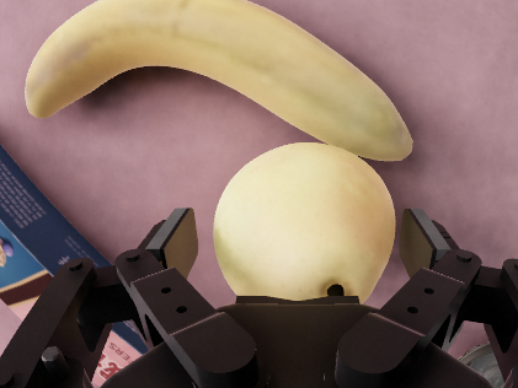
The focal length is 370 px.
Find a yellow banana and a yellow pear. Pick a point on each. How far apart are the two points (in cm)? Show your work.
Yellow banana: pixel (116, 31), depth ≈ 12.2 cm
Yellow pear: pixel (329, 198), depth ≈ 12.1 cm
Gap in the image plane ≈ 10.9 cm
Depth gap = 12.2 - 12.1 = 0.1 cm
Straight-line distance = √(gap in the image plane² + depth gap²) = √(10.9² + 0.1²) = 10.9 cm
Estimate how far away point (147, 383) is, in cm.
6.4
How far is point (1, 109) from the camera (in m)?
0.165
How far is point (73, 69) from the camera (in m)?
0.129
